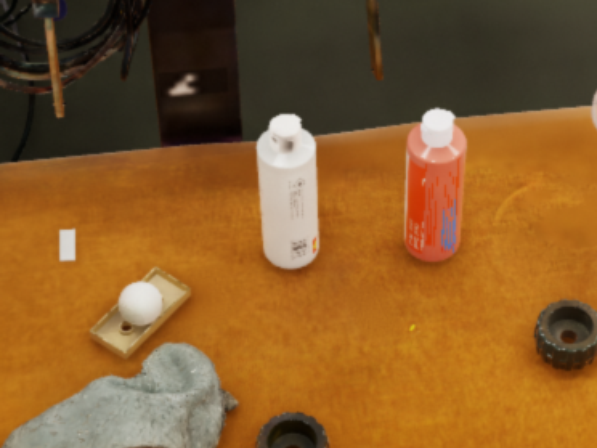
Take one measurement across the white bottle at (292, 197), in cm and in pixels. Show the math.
Real size ~ 4.9 cm
Opposite edges: (260, 199), (317, 197)
Size in pixels = sqrt((317 - 260)**2 + (199 - 197)**2) = 57 px
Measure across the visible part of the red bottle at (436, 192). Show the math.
Real size ~ 5.0 cm
Opposite edges: (406, 191), (463, 193)
Size in pixels = sqrt((463 - 406)**2 + (193 - 191)**2) = 57 px
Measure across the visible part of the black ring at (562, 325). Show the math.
Real size ~ 6.3 cm
Opposite edges: (568, 300), (568, 370)
Size in pixels = 370 - 300 = 70 px
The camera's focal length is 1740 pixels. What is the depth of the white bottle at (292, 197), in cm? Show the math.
Depth = focal length * real size / size in pixels = 1740 * 4.9 / 57 = 149.6 cm
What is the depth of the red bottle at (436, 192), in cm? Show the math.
Depth = focal length * real size / size in pixels = 1740 * 5.0 / 57 = 152.6 cm
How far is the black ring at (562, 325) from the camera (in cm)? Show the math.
Depth = focal length * real size / size in pixels = 1740 * 6.3 / 70 = 156.6 cm
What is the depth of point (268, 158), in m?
1.462
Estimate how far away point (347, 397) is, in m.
1.488
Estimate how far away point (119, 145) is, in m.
2.267
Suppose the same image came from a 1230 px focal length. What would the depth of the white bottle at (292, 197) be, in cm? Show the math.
Depth = focal length * real size / size in pixels = 1230 * 4.9 / 57 = 105.7 cm
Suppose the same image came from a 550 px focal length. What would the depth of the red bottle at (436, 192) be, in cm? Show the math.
Depth = focal length * real size / size in pixels = 550 * 5.0 / 57 = 48.2 cm
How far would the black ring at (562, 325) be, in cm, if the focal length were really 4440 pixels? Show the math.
Depth = focal length * real size / size in pixels = 4440 * 6.3 / 70 = 399.6 cm
